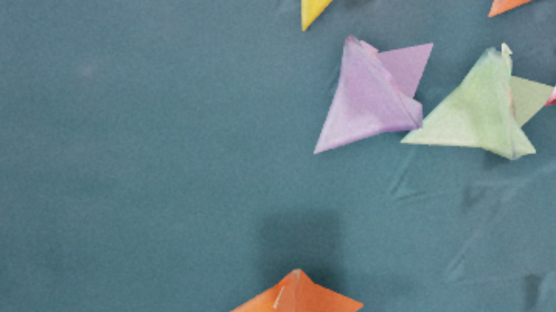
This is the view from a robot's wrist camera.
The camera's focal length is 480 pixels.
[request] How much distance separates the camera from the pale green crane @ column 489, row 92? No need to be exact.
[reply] 6 inches
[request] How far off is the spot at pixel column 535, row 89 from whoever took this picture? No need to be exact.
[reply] 6 inches
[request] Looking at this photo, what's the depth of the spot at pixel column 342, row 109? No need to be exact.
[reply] 7 inches
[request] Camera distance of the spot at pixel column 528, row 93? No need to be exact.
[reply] 6 inches
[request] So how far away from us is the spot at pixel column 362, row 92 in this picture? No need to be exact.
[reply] 7 inches
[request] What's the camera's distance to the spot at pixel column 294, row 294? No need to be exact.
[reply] 7 inches
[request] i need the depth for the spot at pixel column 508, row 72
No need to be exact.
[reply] 5 inches
